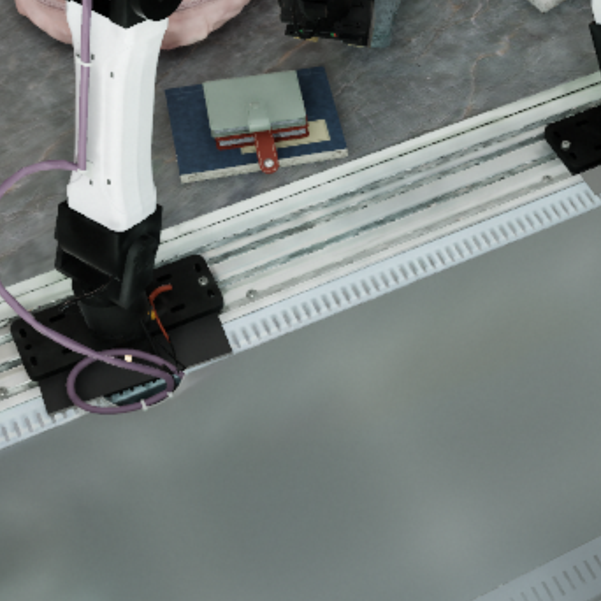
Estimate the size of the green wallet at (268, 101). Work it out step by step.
Real span ≈ 10.3 cm
Edges: (207, 110), (302, 97)
Apparent span = sqrt((302 - 207)^2 + (110 - 97)^2) = 96 px
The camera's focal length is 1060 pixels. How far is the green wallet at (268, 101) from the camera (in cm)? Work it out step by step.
Depth = focal length * real span / apparent span = 1060 * 10.3 / 96 = 113.7 cm
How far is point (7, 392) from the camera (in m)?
1.010
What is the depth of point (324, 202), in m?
1.180
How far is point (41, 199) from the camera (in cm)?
112.8
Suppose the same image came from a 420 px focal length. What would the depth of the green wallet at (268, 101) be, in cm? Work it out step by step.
Depth = focal length * real span / apparent span = 420 * 10.3 / 96 = 45.1 cm
